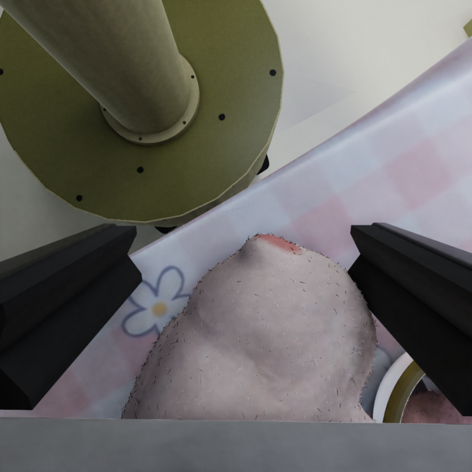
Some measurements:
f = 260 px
The planar move that aligns the end effector with pixel <106, 50> is one hundred forty-nine millimetres left and one hundred fifty-one millimetres up.
In camera coordinates, pixel <106, 50> has a depth of two hundred eighty-one millimetres.
Aligning the claw with pixel <54, 32> in the end effector's frame takes one hundred eighty-four millimetres left and one hundred fifty-five millimetres up.
Relative to my fingers, pixel <162, 107> is on my left.
Pixel <162, 107> lies ahead of the gripper tips, along the gripper axis, by three hundred fifty-seven millimetres.
The forward offset of pixel <54, 32> from the gripper's fingertips along the approach axis is one hundred eighty-nine millimetres.
